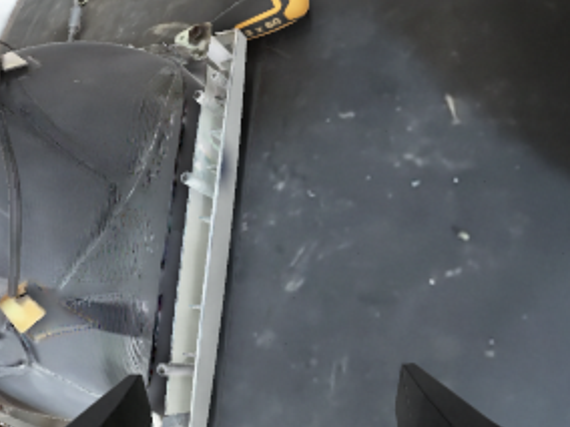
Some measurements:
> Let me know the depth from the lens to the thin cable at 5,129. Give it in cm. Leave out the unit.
19.6
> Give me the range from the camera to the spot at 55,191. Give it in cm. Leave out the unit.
23.3
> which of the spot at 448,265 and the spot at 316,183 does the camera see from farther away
spot at 316,183
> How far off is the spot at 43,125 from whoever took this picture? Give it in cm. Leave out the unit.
23.7
